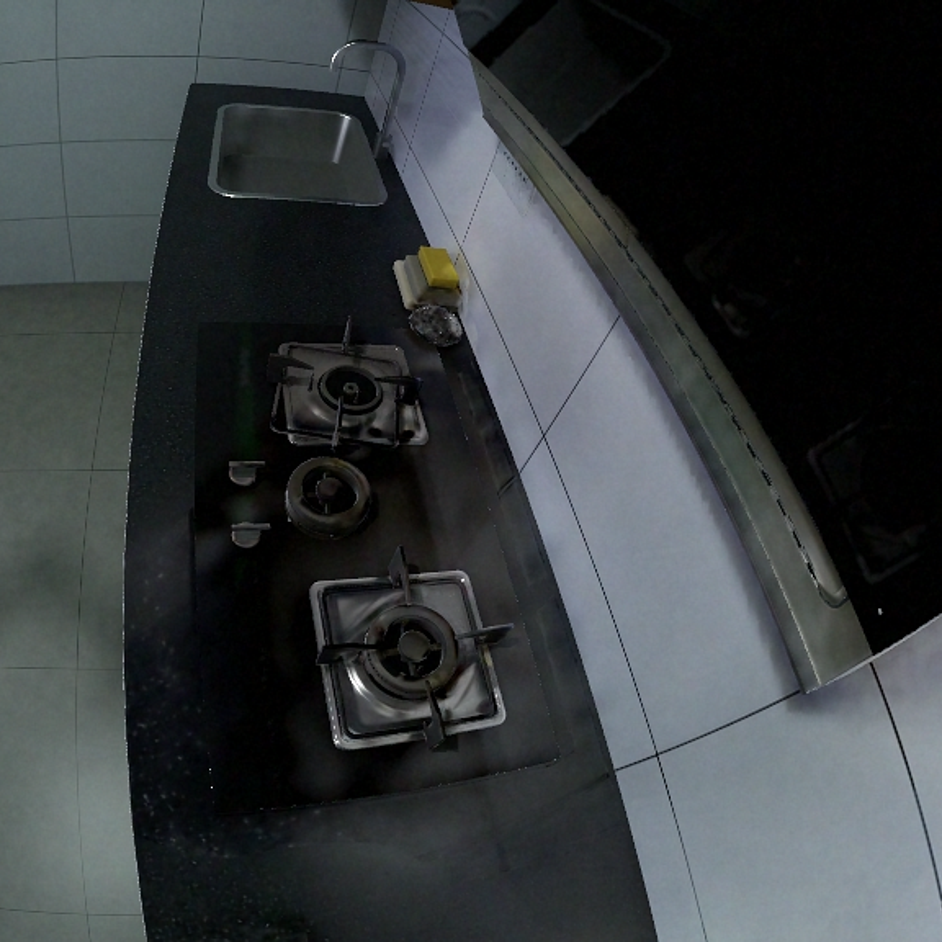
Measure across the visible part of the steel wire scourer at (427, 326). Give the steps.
Real size: about 8.6 cm
Edges: (410, 326), (460, 326)
Apparent size = 460 - 410 = 50 px
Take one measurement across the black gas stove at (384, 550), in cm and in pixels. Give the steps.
Real size: about 39.4 cm
Edges: (196, 569), (498, 539)
Apparent size = sqrt((498 - 196)^2 + (569 - 539)^2) = 303 px
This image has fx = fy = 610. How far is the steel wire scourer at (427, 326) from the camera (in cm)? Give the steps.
Distance from the camera = focal length * real size / apparent size = 610 * 8.6 / 50 = 104.9 cm
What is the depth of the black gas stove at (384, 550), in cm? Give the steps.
Distance from the camera = focal length * real size / apparent size = 610 * 39.4 / 303 = 79.3 cm
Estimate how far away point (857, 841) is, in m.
0.328
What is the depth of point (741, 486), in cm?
41.2
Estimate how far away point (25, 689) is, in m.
1.256
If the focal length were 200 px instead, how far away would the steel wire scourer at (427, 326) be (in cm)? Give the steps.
Distance from the camera = focal length * real size / apparent size = 200 * 8.6 / 50 = 34.4 cm
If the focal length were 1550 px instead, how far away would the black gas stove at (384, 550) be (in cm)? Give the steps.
Distance from the camera = focal length * real size / apparent size = 1550 * 39.4 / 303 = 201.6 cm
